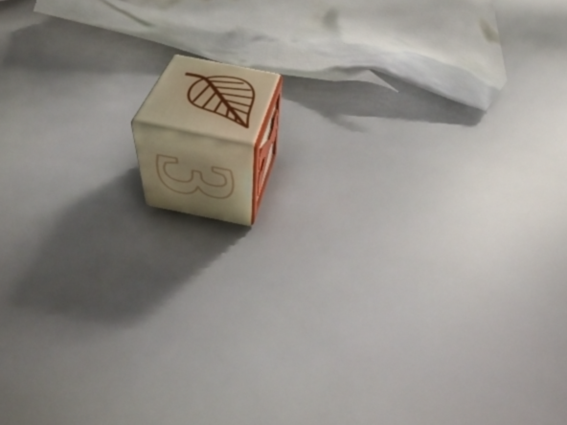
1. Give me the range from the camera to the cube at (206, 167).
13.1cm
2. Verify: the spot at pixel (405, 394) has smaller depth from the camera than the spot at pixel (529, 96). Answer yes or no.
yes
3. Please determine how far apart the cube at (206, 167) and the crumpled white sheet at (303, 26) are.
10.1cm
4. Determine the distance from the spot at pixel (528, 359) to the spot at pixel (405, 394).
3.2cm
5. Between the crumpled white sheet at (303, 26) and the spot at pixel (159, 102), which is nearer the lens?
the spot at pixel (159, 102)
